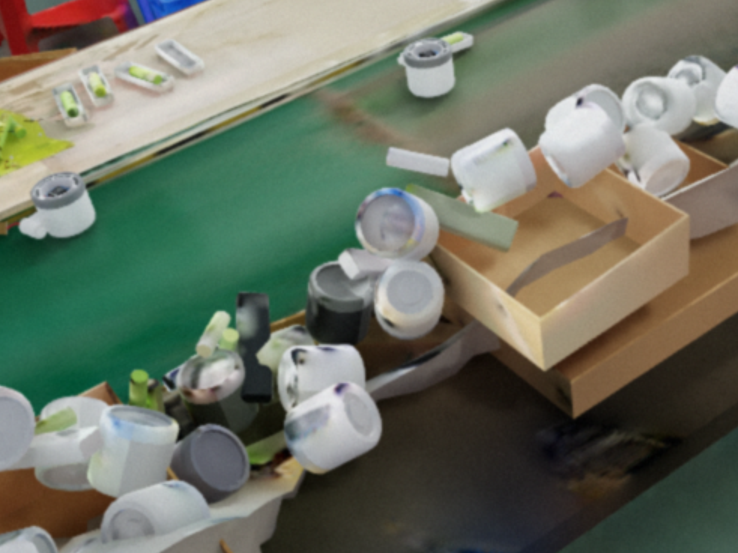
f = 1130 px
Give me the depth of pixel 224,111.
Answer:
Approx. 55.8 inches
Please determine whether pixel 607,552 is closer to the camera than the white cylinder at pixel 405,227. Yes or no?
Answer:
No
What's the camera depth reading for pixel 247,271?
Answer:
Approx. 45.8 inches
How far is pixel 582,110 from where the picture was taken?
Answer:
Approx. 38.4 inches
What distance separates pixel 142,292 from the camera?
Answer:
Approx. 45.9 inches
